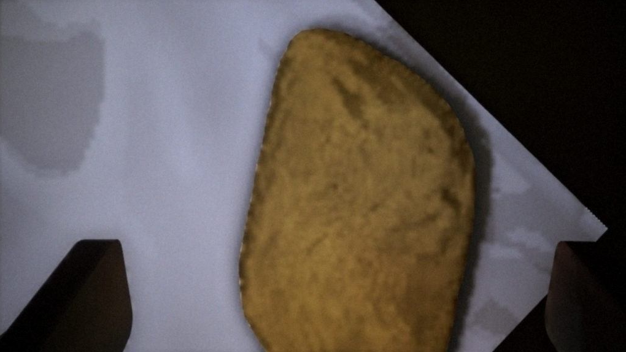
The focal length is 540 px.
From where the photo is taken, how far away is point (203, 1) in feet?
0.518

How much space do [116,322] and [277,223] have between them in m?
0.057

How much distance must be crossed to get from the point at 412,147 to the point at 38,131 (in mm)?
106

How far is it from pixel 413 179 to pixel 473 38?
47 millimetres

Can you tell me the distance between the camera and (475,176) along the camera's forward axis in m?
0.151

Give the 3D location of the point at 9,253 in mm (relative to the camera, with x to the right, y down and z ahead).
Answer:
(-87, 22, 154)

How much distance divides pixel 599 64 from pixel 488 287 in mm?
74

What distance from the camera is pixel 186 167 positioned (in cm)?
15.6

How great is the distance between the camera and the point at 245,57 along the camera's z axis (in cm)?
15.7

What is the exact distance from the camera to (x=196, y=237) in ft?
0.510

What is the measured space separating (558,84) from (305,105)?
75 millimetres

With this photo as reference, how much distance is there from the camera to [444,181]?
5.90 inches

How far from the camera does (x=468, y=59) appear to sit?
0.523 feet

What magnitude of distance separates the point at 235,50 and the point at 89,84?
0.142 feet

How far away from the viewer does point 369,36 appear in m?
0.158

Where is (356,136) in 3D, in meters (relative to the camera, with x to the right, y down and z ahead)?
(0.012, -0.011, 0.150)

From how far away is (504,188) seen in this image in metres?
0.156

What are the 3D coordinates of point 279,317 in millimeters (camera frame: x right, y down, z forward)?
(-9, 39, 149)
